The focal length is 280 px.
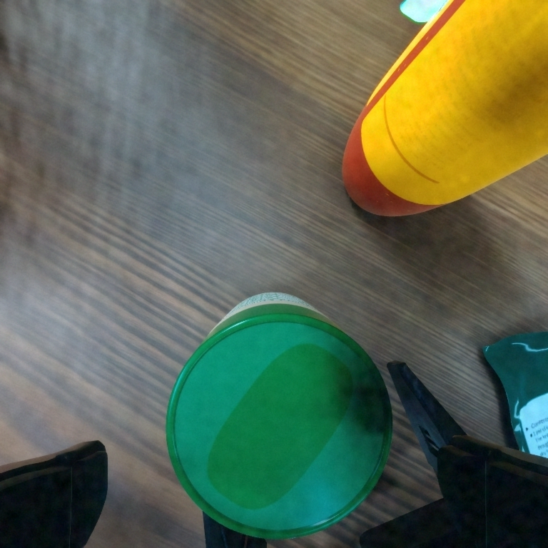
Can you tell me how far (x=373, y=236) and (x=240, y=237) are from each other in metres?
0.080

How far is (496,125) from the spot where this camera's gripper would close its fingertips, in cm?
10.1

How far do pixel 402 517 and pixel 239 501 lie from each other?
0.116 metres

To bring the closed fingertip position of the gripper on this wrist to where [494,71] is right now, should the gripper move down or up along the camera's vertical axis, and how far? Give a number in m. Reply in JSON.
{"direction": "up", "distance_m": 0.092}

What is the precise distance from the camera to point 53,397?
0.164 metres

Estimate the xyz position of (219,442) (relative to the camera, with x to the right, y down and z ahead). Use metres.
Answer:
(-0.016, 0.049, 0.081)

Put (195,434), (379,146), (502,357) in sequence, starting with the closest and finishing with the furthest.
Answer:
(195,434) → (379,146) → (502,357)

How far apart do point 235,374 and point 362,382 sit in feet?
0.121

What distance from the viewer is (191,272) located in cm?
16.5

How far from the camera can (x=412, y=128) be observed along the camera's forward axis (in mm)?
87

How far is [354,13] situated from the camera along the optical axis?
16.5 cm

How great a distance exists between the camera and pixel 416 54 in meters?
0.081

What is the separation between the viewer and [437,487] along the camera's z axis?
0.171 m

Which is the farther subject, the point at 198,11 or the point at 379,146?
the point at 198,11

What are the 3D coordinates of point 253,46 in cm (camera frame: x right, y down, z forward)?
(-1.2, -13.4, 16.4)

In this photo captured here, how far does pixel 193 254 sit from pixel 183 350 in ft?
0.188

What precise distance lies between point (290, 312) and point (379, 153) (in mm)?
72

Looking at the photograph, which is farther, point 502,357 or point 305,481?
point 502,357

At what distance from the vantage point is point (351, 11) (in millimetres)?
165

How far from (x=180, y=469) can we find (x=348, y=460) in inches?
1.93

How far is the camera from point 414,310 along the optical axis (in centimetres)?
16.9

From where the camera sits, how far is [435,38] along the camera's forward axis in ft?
0.239

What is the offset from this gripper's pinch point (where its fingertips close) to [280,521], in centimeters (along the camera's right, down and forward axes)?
(0.2, 2.5, 1.3)

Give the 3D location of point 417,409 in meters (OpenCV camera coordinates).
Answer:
(0.062, 0.058, 0.120)

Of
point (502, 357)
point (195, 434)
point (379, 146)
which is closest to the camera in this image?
point (195, 434)

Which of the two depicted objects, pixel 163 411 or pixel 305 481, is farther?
pixel 163 411

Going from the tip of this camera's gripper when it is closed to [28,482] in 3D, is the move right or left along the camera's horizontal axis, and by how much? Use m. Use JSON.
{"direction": "left", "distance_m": 0.039}
